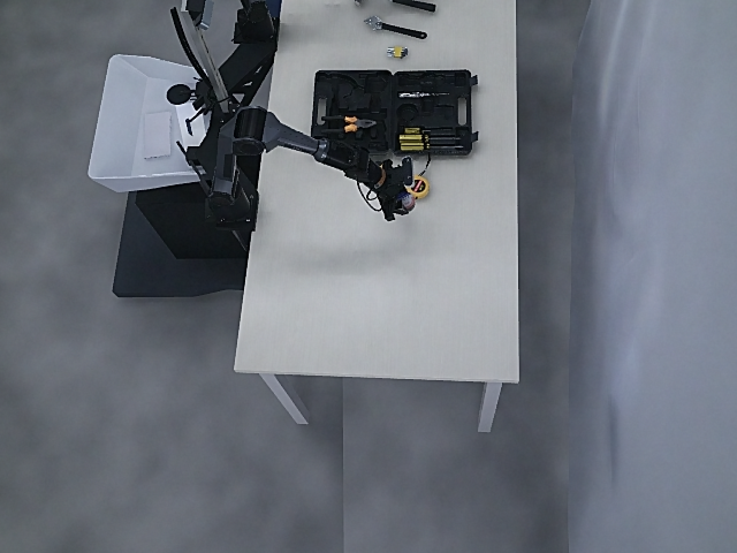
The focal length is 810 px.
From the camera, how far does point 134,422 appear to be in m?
2.76

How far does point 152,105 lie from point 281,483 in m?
1.26

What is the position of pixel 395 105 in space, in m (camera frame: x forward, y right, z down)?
(2.240, 0.075, -0.475)

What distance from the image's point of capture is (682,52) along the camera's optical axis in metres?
1.66

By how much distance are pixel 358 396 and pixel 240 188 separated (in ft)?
3.14

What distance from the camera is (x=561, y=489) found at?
2553mm

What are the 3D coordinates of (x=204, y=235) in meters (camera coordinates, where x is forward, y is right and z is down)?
(2.717, -0.552, -0.138)

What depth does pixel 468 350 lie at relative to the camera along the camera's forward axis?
1.98m

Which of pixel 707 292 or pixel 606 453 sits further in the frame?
pixel 606 453

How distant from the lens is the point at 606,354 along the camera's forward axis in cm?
210.9

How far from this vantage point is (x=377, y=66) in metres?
2.33

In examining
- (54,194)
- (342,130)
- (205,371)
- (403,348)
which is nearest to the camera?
(403,348)

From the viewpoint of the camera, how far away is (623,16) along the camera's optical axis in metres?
2.22

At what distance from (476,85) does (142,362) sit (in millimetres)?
1494

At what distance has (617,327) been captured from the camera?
78.94 inches

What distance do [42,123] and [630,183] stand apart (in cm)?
237.6

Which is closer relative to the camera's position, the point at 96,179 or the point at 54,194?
the point at 96,179
